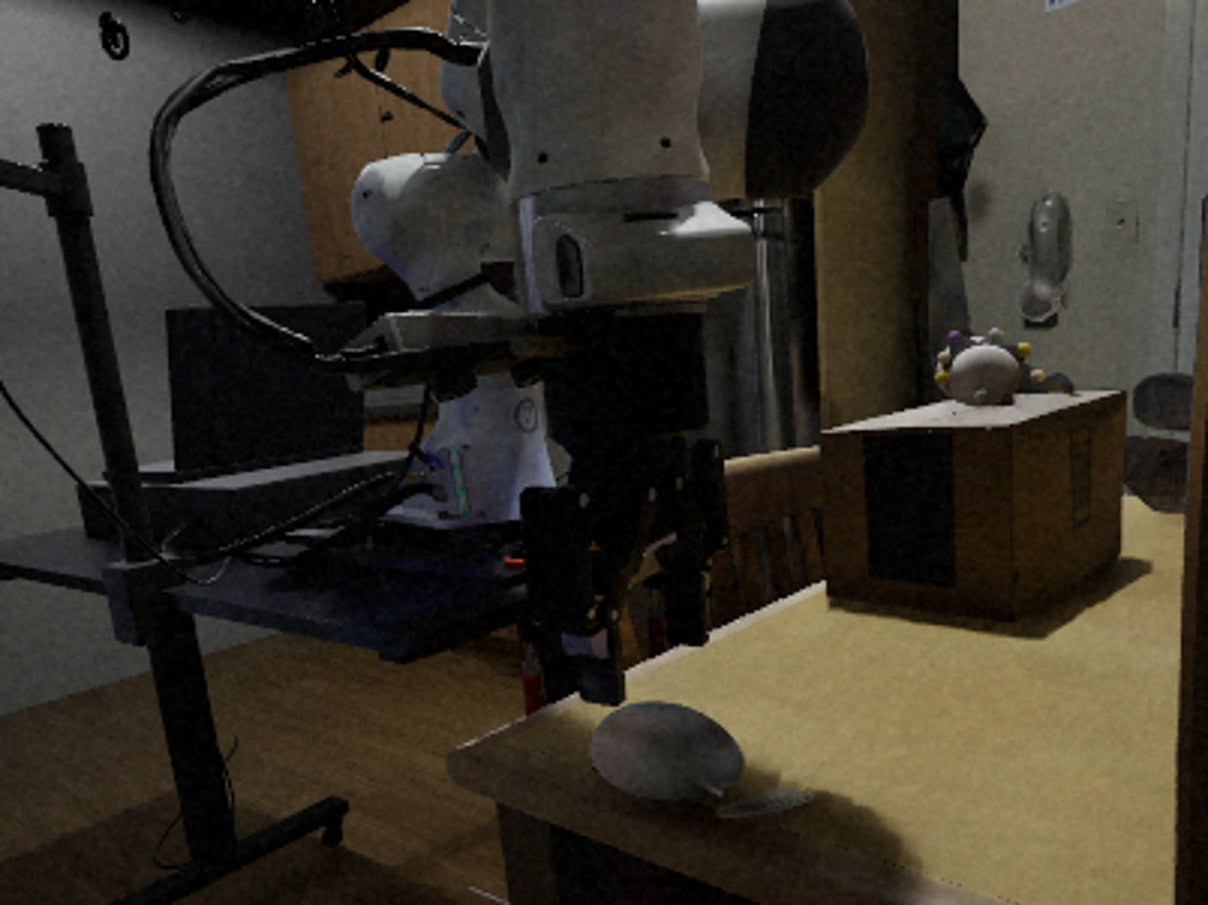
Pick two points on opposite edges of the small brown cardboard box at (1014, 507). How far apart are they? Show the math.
Physical size ≈ 26.3 cm
Edge pixels: (823, 517), (1123, 502)
Size in the image = √((1123 - 823)² + (517 - 502)²) = 300 px
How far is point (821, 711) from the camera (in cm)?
54.7
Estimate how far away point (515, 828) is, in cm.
55.5
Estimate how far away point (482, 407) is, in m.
1.012
